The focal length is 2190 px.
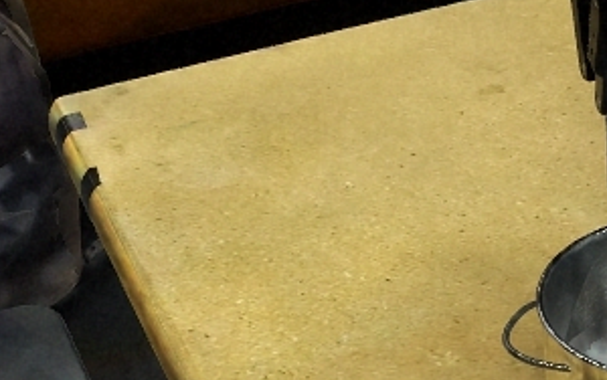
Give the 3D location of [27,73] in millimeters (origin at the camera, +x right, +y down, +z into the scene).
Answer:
(-280, -118, 2214)

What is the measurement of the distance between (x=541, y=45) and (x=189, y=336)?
1.004ft

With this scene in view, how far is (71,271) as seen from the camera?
230.9cm

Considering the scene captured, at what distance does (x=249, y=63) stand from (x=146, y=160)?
0.109m

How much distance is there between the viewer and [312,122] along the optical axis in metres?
1.130

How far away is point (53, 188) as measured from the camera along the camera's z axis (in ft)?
7.468

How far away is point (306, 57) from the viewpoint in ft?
3.911

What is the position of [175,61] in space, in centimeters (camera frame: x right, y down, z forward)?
(-16.3, -16.3, 278.0)

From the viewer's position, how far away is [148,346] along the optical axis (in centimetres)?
224.3

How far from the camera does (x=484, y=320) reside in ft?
3.164

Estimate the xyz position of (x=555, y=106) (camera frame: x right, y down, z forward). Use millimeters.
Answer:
(128, -43, 1121)

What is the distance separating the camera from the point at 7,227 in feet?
7.235

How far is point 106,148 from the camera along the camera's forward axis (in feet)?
3.697

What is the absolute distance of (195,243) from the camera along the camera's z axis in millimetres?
1040
